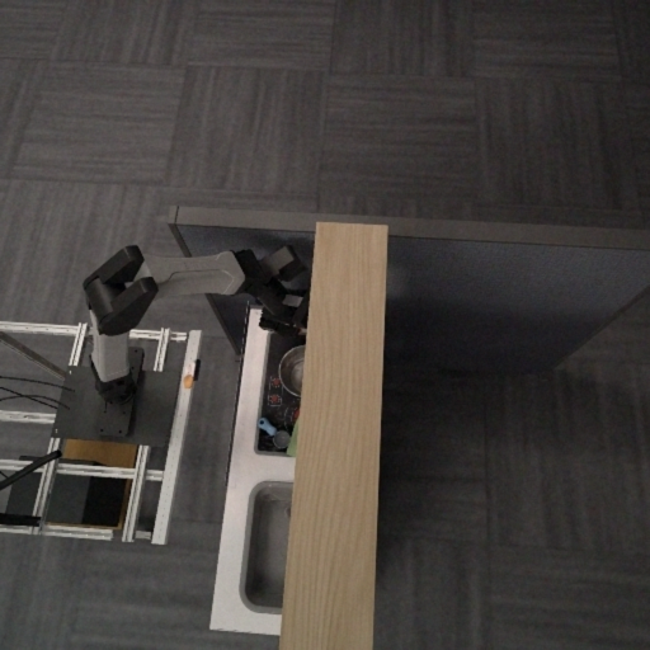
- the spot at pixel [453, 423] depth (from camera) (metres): 1.86
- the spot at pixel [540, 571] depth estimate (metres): 1.70
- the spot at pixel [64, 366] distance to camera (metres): 1.96
